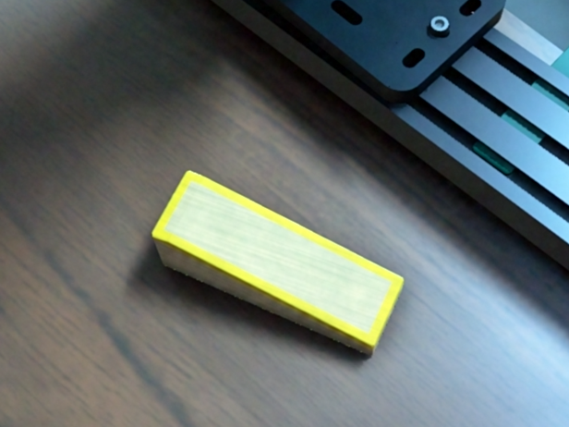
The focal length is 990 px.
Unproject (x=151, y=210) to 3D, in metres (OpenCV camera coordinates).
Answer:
(-0.057, -0.001, 0.425)

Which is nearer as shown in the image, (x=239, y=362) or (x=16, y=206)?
(x=239, y=362)

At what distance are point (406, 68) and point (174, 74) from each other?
0.11m

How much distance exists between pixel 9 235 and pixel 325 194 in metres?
0.14

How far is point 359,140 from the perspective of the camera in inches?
17.16

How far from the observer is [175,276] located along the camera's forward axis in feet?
1.35

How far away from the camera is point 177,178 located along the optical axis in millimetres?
431

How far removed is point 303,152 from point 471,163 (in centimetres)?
7.8

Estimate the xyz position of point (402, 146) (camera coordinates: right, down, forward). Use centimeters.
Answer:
(5.2, -2.9, 43.4)

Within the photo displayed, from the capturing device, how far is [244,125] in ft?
1.45

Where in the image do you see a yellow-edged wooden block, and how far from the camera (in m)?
[295, 276], 0.387 m

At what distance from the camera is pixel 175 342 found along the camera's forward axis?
40.1 cm

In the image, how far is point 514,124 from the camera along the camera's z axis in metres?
0.40

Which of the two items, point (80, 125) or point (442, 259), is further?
point (80, 125)

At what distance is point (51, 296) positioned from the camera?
1.347 feet

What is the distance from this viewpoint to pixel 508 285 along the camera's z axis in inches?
15.98

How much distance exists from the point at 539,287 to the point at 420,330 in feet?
0.17

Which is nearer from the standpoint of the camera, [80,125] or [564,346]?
[564,346]
